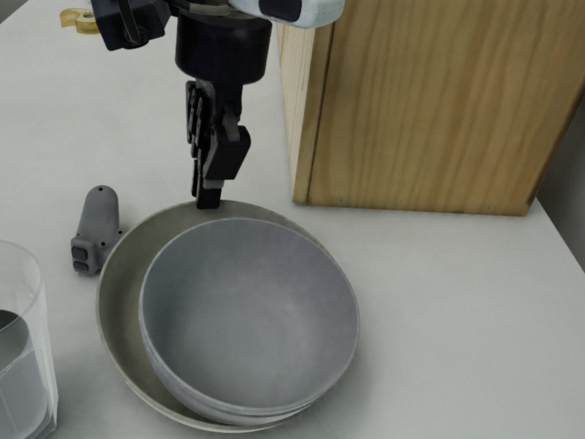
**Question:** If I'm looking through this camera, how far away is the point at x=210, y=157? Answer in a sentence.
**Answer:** I'd say 43.2 cm.

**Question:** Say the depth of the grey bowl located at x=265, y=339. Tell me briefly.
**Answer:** Around 46.6 cm.

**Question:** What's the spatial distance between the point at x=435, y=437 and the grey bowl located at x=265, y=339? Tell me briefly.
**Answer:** Roughly 16.1 cm.

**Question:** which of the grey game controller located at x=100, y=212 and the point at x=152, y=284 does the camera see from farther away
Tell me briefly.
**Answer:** Farther: the grey game controller located at x=100, y=212

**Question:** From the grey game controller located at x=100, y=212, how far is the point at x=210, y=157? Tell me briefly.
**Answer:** Approximately 18.3 cm.

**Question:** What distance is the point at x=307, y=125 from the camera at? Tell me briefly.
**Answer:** Somewhere near 59.8 cm.

